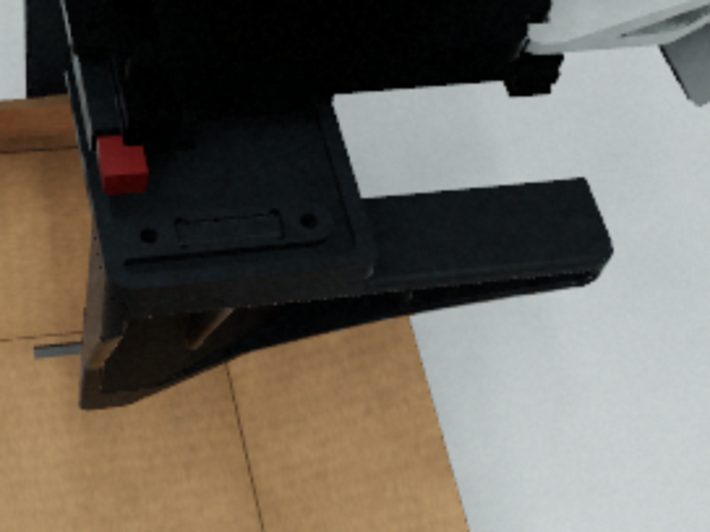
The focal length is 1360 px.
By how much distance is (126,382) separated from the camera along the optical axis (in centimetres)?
30.5

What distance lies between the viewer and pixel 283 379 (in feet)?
1.419

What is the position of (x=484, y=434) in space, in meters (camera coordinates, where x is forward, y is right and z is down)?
(0.464, 0.043, 0.057)

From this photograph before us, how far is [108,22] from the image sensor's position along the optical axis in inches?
10.07

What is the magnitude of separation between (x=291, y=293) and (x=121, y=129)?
4.3cm

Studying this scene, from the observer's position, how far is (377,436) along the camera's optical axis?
1.370ft

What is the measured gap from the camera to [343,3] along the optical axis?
256 mm

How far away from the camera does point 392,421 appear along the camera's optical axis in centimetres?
41.8

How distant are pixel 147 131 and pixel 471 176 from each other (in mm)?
281

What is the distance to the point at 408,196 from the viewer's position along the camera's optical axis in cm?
27.0

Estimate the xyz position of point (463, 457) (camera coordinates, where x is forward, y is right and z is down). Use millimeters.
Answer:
(458, 36, 64)

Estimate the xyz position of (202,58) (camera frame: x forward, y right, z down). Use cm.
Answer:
(24.8, -2.8, -3.7)

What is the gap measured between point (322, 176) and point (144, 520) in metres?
0.181

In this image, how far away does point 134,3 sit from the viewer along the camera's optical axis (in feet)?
0.847

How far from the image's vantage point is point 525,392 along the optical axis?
0.477 m

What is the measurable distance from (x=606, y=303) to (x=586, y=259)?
23.9 centimetres
